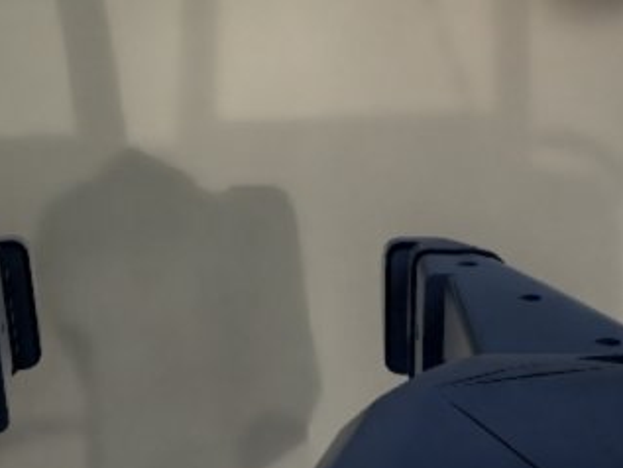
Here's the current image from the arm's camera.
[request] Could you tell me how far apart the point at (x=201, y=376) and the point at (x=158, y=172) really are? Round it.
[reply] approximately 1 inch
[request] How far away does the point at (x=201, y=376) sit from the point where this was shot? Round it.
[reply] approximately 6 inches
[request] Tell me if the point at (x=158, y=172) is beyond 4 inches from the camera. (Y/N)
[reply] Y
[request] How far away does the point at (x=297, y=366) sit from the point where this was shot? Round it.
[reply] approximately 6 inches
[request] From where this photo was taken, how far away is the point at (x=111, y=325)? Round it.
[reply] approximately 6 inches
